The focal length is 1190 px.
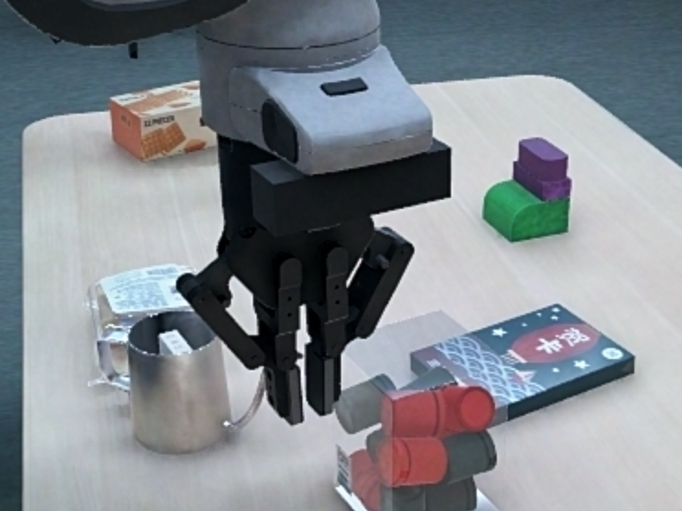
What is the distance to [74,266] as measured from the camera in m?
1.112

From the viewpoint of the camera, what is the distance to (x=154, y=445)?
2.760 feet

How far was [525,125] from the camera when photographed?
142.8cm

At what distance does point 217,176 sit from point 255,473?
538mm

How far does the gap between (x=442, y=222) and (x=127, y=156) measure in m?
0.390

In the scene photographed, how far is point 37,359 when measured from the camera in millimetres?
965

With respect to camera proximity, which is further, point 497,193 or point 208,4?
point 497,193

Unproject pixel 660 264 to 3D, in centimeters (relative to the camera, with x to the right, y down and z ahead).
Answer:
(29.6, 0.8, 108.8)

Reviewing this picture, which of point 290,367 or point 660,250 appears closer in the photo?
point 290,367

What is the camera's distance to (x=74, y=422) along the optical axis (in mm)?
884

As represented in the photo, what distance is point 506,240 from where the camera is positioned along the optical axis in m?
1.141

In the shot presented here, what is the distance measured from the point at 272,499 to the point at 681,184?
662mm

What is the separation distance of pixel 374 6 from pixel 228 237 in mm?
138

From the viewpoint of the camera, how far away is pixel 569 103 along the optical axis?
149.7 centimetres

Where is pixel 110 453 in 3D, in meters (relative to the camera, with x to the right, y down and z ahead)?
(-0.160, 0.138, 0.848)

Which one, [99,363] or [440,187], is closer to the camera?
[440,187]

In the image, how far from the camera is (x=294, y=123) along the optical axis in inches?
20.25
